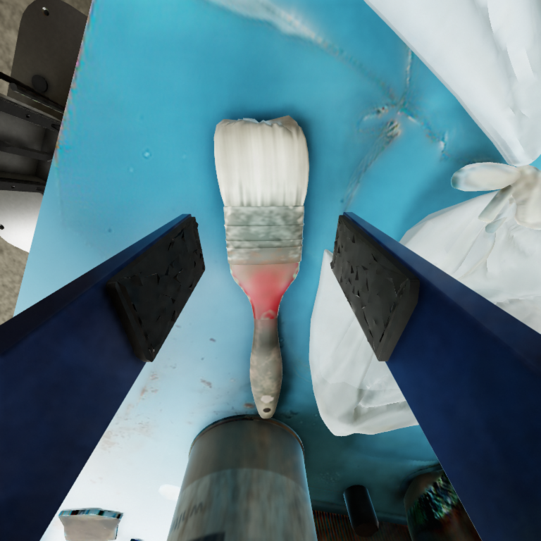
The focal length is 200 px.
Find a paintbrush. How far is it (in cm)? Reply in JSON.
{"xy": [270, 244], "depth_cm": 11.2}
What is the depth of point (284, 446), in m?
0.166
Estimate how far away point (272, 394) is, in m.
0.158
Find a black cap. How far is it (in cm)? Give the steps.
Location: (363, 518)
Edge pixels: (348, 515), (373, 507)
Apparent size = √((373 - 348)² + (515 - 507)²) = 26 px
Actual size ≈ 2.5 cm
Depth = focal length · actual size / apparent size = 200 · 2.5 / 26 = 19.2 cm
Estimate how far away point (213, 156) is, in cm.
10.7
